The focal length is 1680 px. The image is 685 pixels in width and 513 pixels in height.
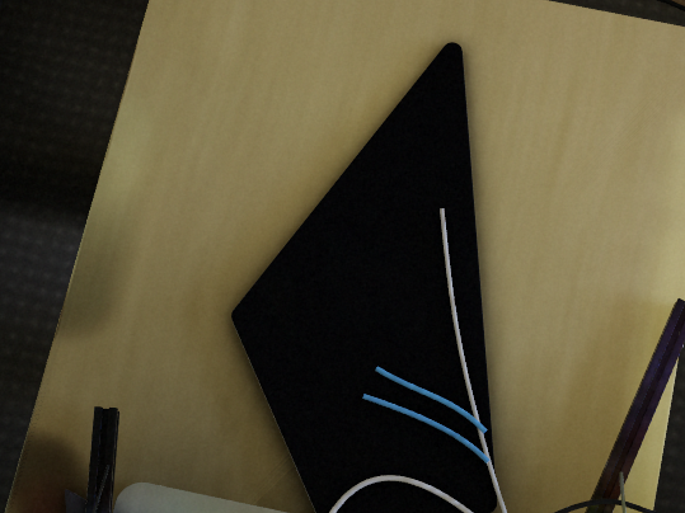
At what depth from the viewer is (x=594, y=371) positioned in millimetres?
1888

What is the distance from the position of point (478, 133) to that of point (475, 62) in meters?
0.092

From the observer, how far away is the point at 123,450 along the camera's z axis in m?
1.859

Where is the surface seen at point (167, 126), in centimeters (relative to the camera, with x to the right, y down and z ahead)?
(-20.7, -15.4, 197.8)

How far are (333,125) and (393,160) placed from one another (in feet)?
0.291

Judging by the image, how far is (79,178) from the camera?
2.762 m

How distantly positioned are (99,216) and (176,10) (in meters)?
0.276

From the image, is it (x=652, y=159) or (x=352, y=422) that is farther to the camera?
(x=652, y=159)

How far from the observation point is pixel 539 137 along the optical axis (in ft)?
6.479

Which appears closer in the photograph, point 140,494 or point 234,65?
point 140,494

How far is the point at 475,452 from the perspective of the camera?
1815 mm

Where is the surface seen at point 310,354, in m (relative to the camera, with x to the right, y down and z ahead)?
(-0.035, 0.110, 1.869)

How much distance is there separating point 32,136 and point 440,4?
3.263ft

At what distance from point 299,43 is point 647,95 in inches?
16.49

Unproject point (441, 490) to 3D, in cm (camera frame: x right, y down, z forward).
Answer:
(10.7, 25.4, 181.9)

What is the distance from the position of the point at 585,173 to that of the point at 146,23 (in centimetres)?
55.4

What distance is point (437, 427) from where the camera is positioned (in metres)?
1.823

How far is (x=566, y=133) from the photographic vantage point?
1.976 metres

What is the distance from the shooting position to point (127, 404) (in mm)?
1875

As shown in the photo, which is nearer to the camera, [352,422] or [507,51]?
[352,422]

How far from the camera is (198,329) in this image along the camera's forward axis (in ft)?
6.240
